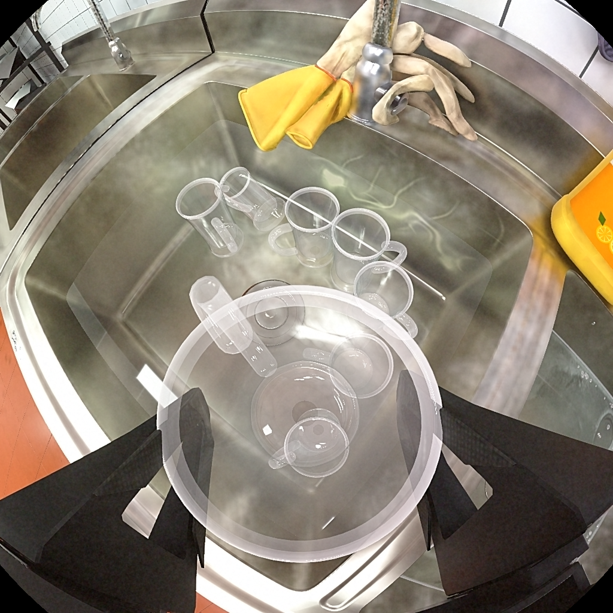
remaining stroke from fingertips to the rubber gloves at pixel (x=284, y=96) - 27.5 cm
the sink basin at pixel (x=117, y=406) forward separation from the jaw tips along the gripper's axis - 11.0 cm
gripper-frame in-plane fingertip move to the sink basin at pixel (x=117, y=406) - 19.9 cm to the left, 13.4 cm down
